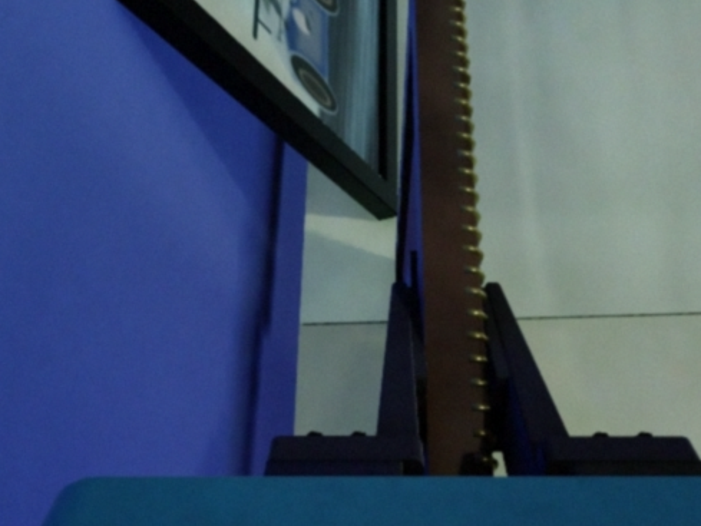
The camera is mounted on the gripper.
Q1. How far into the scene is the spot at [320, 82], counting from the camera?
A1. Around 0.425 m

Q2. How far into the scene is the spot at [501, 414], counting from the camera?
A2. Around 0.159 m

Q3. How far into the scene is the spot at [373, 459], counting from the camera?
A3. Around 0.122 m

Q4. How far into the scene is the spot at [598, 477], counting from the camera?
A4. Around 0.110 m

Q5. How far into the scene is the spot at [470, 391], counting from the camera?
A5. Around 0.159 m

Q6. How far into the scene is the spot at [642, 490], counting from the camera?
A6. Around 0.107 m

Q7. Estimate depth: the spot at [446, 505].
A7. Around 0.106 m

